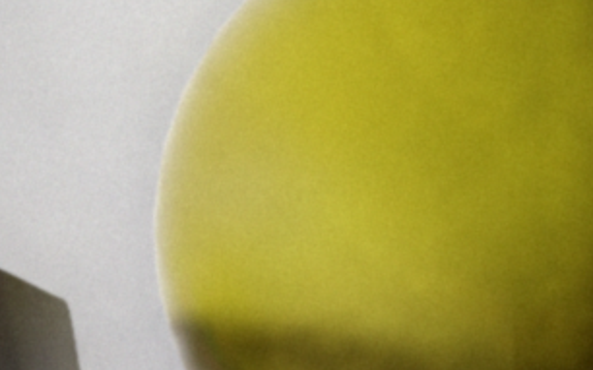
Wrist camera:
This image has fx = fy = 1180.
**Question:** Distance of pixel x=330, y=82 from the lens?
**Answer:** 8.8 cm

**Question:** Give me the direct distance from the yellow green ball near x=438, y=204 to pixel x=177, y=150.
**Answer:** 2.7 cm

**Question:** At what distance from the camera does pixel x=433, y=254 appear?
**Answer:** 8.3 cm

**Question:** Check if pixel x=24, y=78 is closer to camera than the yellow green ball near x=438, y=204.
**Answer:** Nope

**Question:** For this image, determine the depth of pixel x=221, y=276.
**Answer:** 9.3 cm

